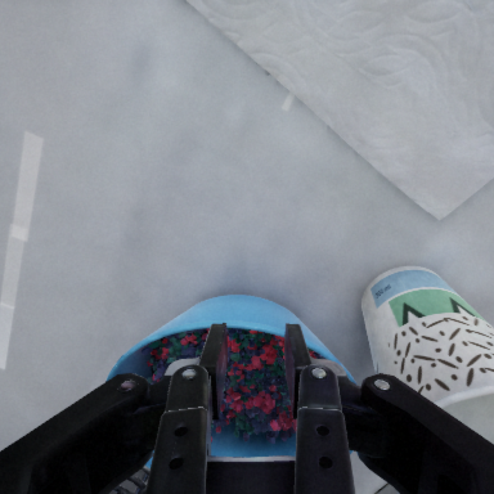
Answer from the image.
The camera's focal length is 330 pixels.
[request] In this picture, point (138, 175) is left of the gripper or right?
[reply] left
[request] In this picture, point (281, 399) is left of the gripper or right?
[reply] right
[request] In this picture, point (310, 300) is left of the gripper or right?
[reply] right
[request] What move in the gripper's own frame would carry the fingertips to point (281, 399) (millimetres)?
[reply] 21 mm right, 102 mm down and 95 mm forward
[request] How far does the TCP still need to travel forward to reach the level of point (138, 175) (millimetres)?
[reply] 78 mm
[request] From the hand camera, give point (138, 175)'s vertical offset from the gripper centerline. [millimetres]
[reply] 75 mm up
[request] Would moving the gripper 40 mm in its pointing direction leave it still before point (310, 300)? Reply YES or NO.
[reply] YES
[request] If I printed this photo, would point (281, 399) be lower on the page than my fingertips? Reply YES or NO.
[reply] YES
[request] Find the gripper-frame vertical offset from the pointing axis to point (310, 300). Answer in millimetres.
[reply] 19 mm down
